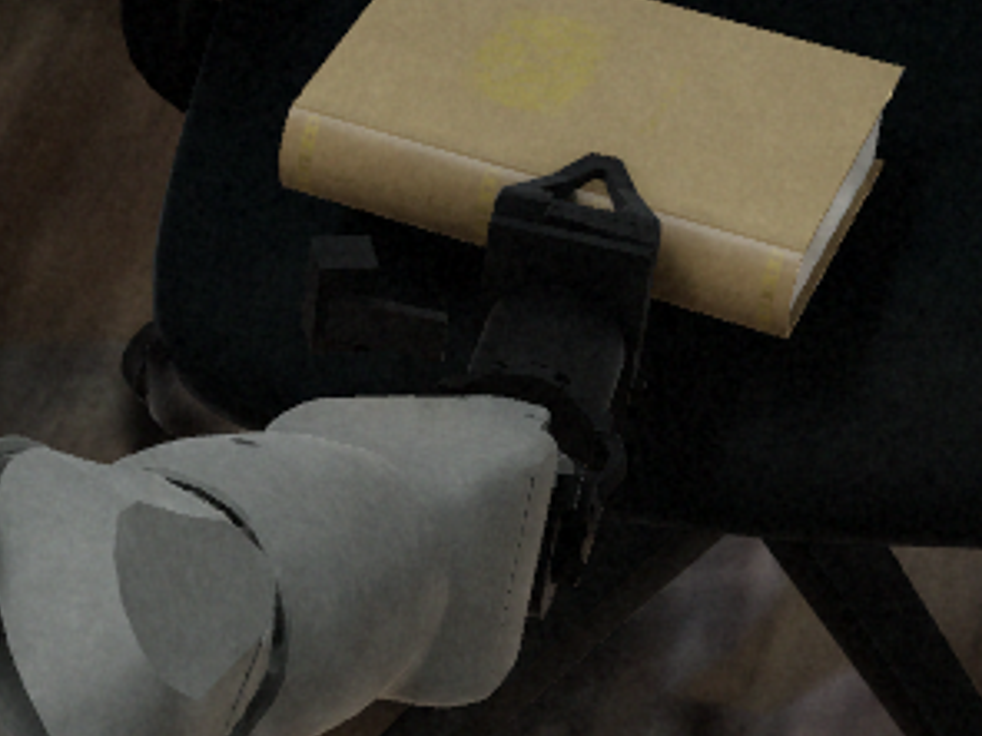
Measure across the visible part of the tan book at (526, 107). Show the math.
True span ≈ 23.4 cm
Edges: (332, 49), (858, 207)
Apparent span = √((858 - 332)² + (207 - 49)²) = 549 px
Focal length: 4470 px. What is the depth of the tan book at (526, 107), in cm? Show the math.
Depth = focal length · true span / apparent span = 4470 · 23.4 / 549 = 190.5 cm
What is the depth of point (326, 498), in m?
1.415
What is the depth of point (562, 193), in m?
1.816
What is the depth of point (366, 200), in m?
1.865
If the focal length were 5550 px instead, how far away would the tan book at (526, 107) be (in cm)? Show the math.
Depth = focal length · true span / apparent span = 5550 · 23.4 / 549 = 236.6 cm
